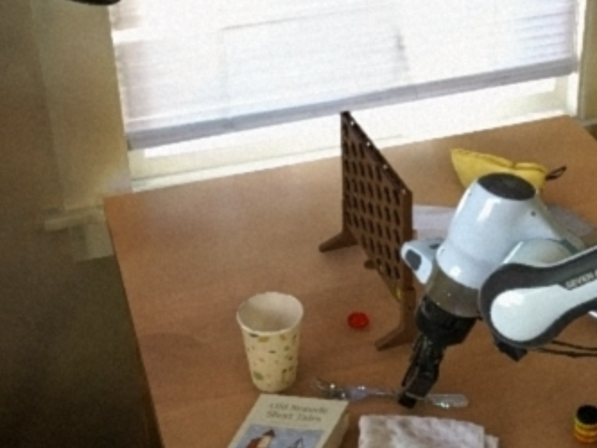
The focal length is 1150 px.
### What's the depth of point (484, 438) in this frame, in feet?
4.8

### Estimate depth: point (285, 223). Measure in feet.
6.3

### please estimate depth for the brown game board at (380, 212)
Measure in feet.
5.4

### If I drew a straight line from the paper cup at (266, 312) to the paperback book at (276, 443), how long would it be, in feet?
0.7

